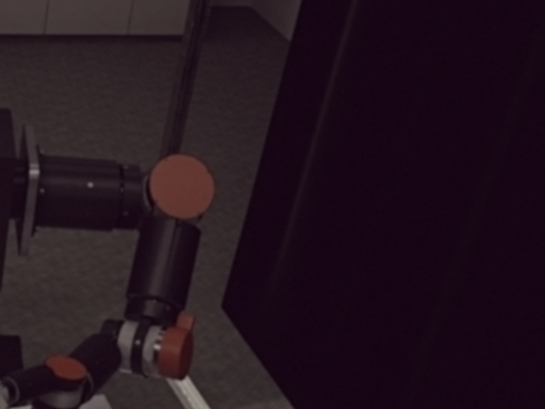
How far does pixel (456, 15) lie from the point of view of this shot?

8.2ft

How far does pixel (184, 72) lie from the point of view of this shot?

9.6ft

How far does pixel (488, 20) lie from the point of view of this shot?

7.9ft

